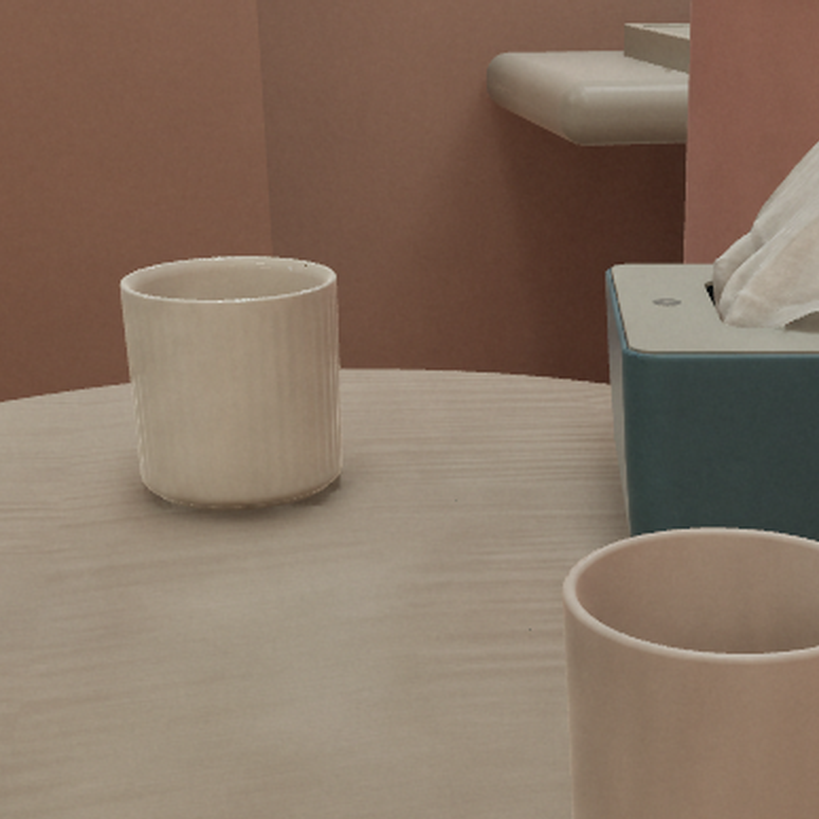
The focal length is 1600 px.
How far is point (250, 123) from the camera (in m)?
2.465
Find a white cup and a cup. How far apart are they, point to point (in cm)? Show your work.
White cup: at (212, 426), depth ≈ 67.1 cm
Cup: at (741, 762), depth ≈ 33.8 cm
Gap across the image ≈ 21.3 cm
Depth gap = 67.1 - 33.8 = 33.3 cm
Total distance = √(gap across the image² + depth gap²) = √(21.3² + 33.3²) = 39.5 cm
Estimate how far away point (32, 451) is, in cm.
76.4
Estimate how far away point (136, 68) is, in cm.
239.2
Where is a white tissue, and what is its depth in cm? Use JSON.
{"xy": [754, 280], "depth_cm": 64.3}
